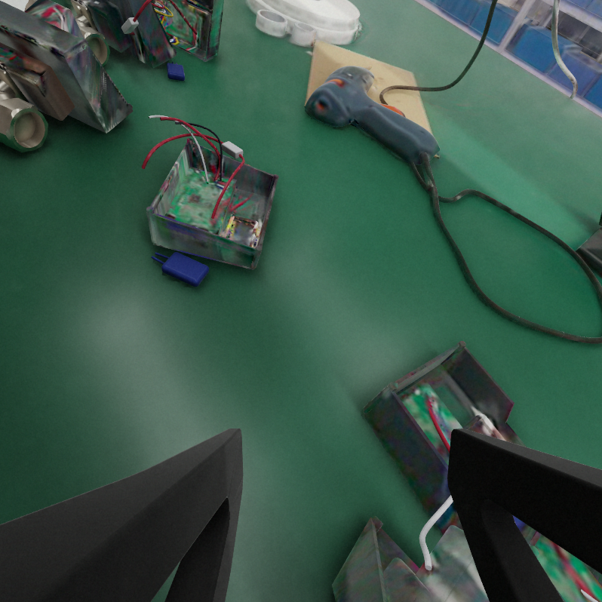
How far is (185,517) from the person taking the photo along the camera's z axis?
1.78 inches

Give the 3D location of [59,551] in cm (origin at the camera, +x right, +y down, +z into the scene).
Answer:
(-1.8, 1.9, 2.7)

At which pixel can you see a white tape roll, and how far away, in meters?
(315, 12), 0.576 meters

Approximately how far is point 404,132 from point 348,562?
1.350ft

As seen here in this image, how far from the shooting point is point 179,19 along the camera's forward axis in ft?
1.44

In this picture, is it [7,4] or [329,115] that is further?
[329,115]

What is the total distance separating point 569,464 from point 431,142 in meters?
0.44

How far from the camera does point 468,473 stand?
0.07 m

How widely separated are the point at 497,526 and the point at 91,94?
0.35 metres

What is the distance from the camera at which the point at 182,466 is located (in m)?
0.05

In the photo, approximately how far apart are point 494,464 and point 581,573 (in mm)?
199

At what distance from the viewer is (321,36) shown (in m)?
0.59

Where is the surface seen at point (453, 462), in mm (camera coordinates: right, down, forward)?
(33, 35, 79)

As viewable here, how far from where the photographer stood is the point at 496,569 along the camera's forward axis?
6.2 centimetres

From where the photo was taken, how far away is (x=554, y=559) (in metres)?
0.18

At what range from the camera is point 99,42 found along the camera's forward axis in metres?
0.36

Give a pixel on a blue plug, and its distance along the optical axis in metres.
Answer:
(193, 273), 0.239 metres

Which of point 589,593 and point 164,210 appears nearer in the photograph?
point 589,593

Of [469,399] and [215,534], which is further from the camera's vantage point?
[469,399]
